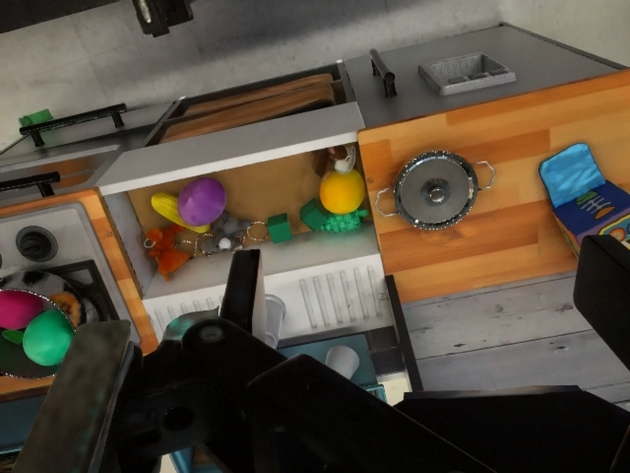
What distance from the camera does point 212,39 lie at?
46.79 inches

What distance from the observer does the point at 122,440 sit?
107 millimetres

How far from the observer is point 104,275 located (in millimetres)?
751

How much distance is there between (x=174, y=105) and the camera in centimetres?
116.4

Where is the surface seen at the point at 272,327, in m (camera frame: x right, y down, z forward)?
(-0.054, 0.114, 0.730)

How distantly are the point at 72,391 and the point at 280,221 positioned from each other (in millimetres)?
735

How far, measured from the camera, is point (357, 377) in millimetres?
671

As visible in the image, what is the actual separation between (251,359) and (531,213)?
27.42 inches

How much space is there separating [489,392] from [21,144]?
124.2 cm

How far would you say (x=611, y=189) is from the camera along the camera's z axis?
0.691 metres

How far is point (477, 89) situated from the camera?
0.777m

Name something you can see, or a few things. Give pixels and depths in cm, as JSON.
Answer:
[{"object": "pot lid", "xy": [428, 184], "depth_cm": 68.2}, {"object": "drawer", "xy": [131, 126], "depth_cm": 106.6}, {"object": "purple rounded toy", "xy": [204, 210], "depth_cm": 76.2}]

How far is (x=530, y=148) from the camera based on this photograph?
700 mm

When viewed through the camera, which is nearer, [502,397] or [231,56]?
[502,397]

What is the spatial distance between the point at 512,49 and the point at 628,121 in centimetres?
31.0

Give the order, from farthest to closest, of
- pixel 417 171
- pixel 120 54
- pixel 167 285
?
pixel 120 54 → pixel 167 285 → pixel 417 171

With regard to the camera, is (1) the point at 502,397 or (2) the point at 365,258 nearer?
(1) the point at 502,397

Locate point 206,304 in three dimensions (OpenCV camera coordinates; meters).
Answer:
(-0.147, 0.092, 0.790)
